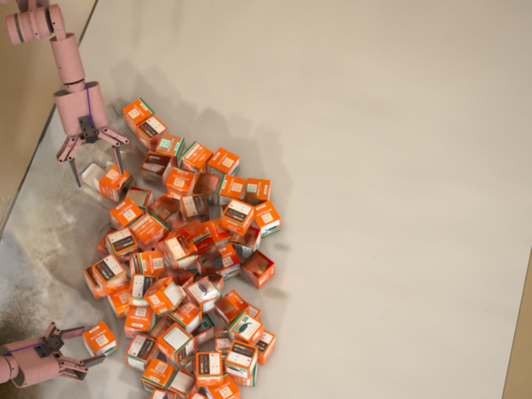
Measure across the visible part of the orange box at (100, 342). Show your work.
Real span ≈ 6.6 cm
Edge pixels: (91, 327), (108, 355)
Apparent span = √((108 − 91)² + (355 − 327)²) = 33 px
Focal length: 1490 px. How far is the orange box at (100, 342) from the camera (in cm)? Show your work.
Distance = focal length × real span / apparent span = 1490 × 6.6 / 33 = 298.0 cm
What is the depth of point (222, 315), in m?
2.858
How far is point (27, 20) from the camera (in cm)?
276.1
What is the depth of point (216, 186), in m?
3.054
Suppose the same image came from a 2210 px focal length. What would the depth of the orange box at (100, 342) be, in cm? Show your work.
Distance = focal length × real span / apparent span = 2210 × 6.6 / 33 = 442.0 cm
